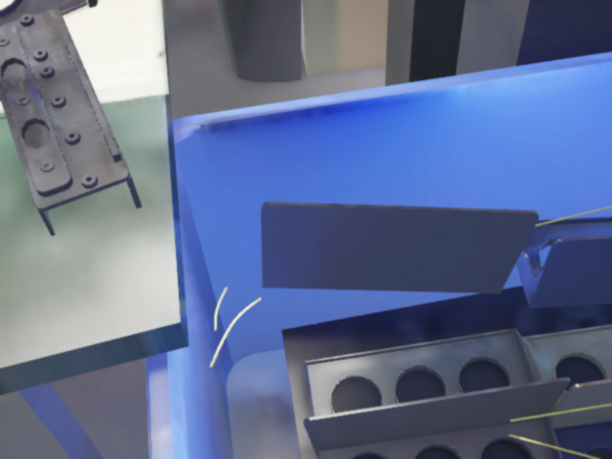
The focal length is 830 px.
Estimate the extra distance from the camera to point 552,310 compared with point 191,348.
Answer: Approximately 16 centimeters
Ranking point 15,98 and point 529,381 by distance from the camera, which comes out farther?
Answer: Point 529,381
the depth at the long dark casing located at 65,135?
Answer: Approximately 43 centimeters
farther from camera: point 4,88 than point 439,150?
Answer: No
